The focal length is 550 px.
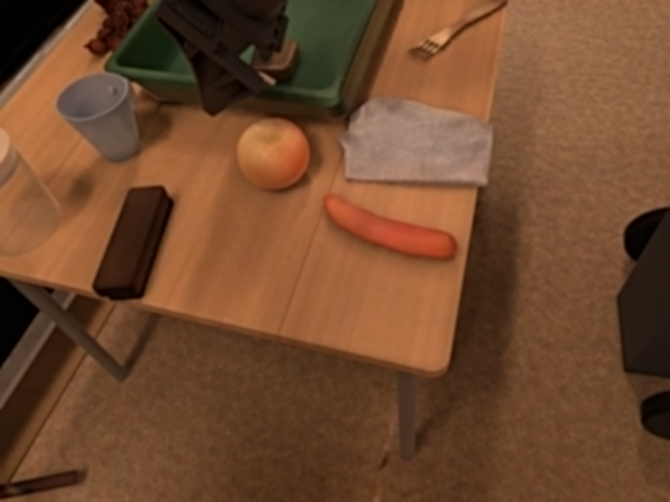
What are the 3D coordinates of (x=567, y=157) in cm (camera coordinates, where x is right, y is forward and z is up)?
(48.3, 114.9, 19.5)

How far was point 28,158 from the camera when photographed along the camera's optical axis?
2.069 feet

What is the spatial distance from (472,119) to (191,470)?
66.1 cm

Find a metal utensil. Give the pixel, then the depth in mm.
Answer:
[448,31], 678 mm

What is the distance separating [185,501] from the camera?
0.83 metres

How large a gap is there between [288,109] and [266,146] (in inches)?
4.30

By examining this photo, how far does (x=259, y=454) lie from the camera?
0.86 m

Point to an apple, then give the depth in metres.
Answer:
(275,166), 0.519 metres

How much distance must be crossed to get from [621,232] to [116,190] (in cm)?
88.2

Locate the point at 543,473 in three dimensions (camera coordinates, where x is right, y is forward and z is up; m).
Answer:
(0.301, 0.800, -0.322)

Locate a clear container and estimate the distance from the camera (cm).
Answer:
(33, 225), 52.8 cm

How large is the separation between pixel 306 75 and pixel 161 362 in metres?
0.58

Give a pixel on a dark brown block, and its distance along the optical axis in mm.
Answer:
(146, 233), 513 mm

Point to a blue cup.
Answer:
[108,116]

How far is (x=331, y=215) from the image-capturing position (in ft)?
1.69

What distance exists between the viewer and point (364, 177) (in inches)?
21.84

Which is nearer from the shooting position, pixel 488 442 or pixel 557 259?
pixel 488 442

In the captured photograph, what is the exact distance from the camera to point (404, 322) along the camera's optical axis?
0.46 m

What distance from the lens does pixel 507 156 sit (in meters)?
1.17

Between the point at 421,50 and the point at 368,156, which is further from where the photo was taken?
the point at 421,50

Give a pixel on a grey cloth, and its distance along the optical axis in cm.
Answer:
(452, 152), 55.9 cm

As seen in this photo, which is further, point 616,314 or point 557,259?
point 557,259

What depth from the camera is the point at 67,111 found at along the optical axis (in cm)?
57.2
